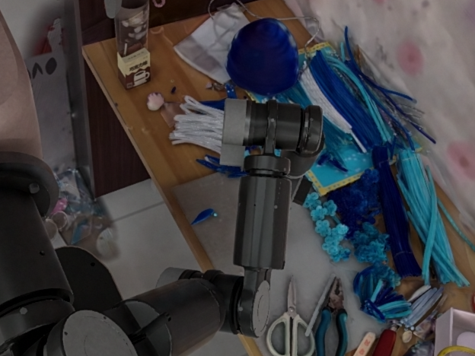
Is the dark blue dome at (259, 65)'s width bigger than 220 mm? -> No
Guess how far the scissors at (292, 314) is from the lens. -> 1099 mm
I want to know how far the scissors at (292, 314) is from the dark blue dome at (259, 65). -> 544 mm
